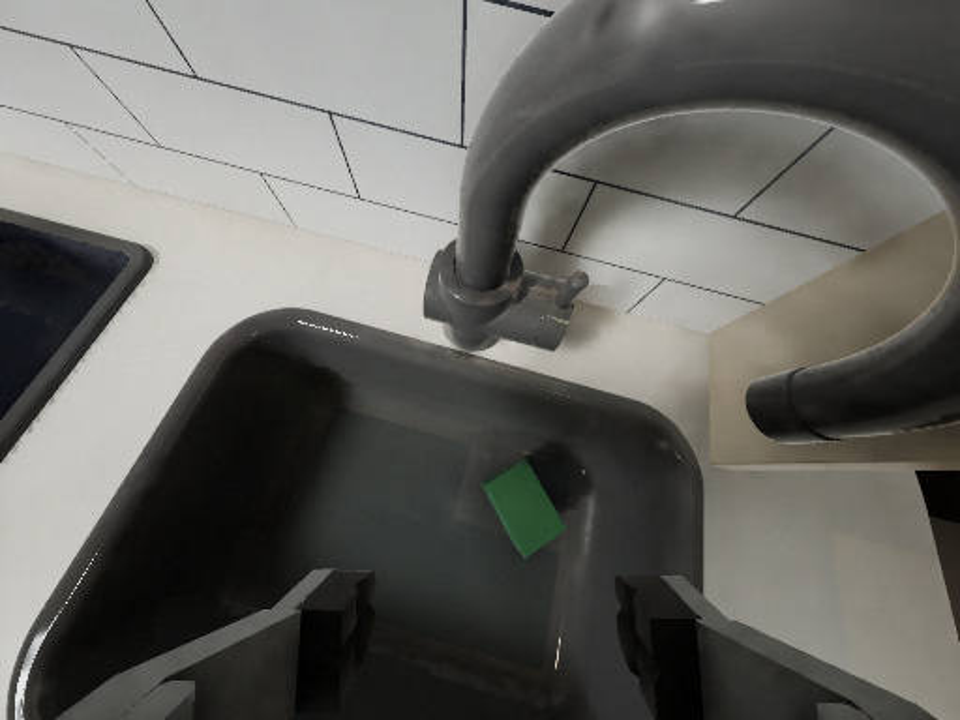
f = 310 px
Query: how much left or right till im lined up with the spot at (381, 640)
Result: Looks like 6 centimeters to the left.
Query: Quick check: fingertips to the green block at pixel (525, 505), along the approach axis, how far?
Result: Roughly 8 centimeters ahead of the tips.
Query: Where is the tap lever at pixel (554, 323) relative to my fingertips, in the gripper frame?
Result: Shift 3 centimeters to the right, 8 centimeters up and 4 centimeters forward.
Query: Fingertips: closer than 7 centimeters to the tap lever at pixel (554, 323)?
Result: no
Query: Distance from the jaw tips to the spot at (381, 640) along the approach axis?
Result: Roughly 10 centimeters ahead of the tips.
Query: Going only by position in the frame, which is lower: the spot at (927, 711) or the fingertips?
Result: The spot at (927, 711) is lower in the frame.
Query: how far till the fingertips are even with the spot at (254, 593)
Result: Close to 9 centimeters.
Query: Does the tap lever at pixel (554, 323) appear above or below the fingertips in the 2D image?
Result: The tap lever at pixel (554, 323) appears above the fingertips in the 2D image.
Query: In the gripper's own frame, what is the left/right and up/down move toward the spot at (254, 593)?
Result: The sideways and vertical offset from the gripper's axis to the spot at (254, 593) is 13 centimeters to the left and 6 centimeters down.
